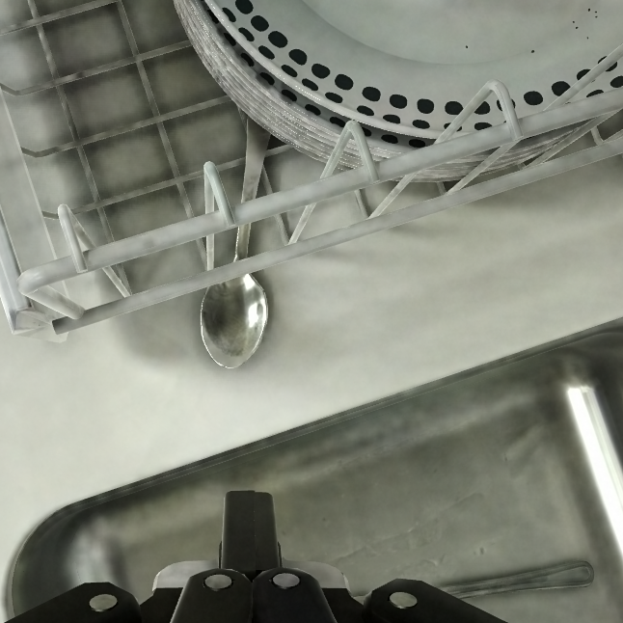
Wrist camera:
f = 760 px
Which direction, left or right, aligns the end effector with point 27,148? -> Left.
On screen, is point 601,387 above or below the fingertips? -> Above.
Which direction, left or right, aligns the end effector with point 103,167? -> Left.
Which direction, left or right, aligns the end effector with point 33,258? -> Left.
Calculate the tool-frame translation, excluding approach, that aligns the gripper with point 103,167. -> Left by 73 mm and up by 82 mm.
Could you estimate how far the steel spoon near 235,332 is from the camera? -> 409 mm.
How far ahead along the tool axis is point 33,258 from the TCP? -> 156 mm.
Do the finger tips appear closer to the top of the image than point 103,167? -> No.
